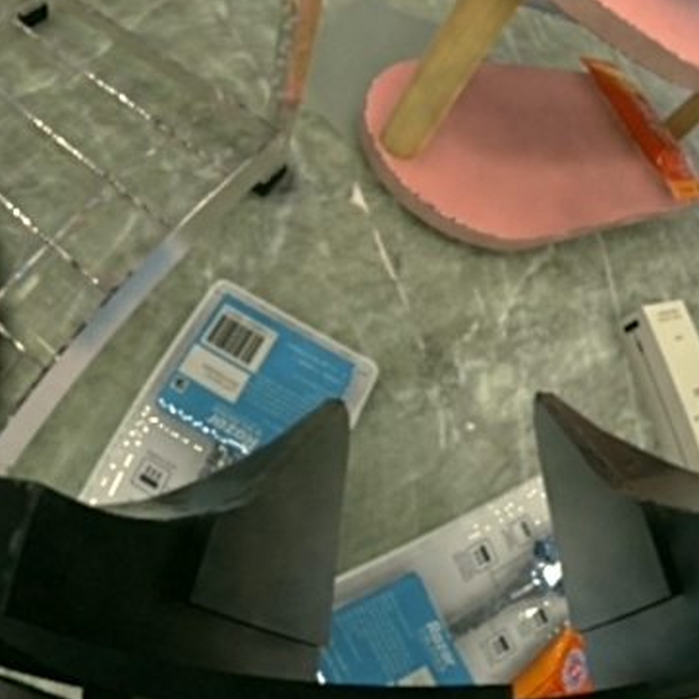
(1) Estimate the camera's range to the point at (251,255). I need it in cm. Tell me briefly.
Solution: About 29.9 centimetres from the camera.
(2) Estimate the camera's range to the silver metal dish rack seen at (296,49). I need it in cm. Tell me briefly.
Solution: About 21.0 centimetres from the camera.
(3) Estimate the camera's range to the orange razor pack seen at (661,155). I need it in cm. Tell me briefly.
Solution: About 41.1 centimetres from the camera.
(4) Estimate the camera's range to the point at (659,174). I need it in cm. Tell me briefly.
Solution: About 43.3 centimetres from the camera.
